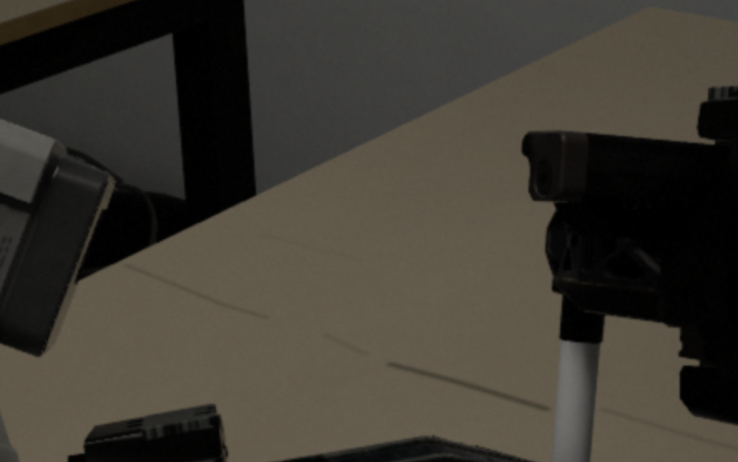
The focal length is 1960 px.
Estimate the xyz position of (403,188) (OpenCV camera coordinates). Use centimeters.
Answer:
(2.0, -2.5, 117.6)

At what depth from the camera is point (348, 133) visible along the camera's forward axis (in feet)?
7.72

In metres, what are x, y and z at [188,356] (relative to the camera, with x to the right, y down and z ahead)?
(-0.091, 0.063, 0.984)

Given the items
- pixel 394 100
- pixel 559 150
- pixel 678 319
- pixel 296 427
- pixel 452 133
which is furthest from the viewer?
pixel 394 100

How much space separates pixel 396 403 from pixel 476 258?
0.554 ft

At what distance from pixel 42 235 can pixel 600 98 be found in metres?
0.93

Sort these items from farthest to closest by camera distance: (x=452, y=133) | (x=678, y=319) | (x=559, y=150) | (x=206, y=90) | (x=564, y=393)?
(x=206, y=90)
(x=452, y=133)
(x=564, y=393)
(x=678, y=319)
(x=559, y=150)

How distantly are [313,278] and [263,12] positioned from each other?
134.5 cm

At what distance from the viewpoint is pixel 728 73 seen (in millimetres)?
1343

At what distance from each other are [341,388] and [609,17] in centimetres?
118.3

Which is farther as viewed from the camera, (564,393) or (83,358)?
(83,358)

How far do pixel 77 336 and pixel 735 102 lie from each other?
69.1 cm

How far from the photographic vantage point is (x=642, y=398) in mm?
928

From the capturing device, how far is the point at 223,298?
3.428 feet

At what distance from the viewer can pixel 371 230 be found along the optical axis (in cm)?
112.1

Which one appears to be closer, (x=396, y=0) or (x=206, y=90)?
(x=206, y=90)

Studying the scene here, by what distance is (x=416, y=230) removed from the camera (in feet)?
3.67

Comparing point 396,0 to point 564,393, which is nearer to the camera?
point 564,393

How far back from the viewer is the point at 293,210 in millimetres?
1152

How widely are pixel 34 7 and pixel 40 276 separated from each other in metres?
1.17

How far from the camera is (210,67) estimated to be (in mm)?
1727

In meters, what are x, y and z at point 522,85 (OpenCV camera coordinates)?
(0.105, -0.099, 1.337)

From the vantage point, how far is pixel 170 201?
2.31 meters
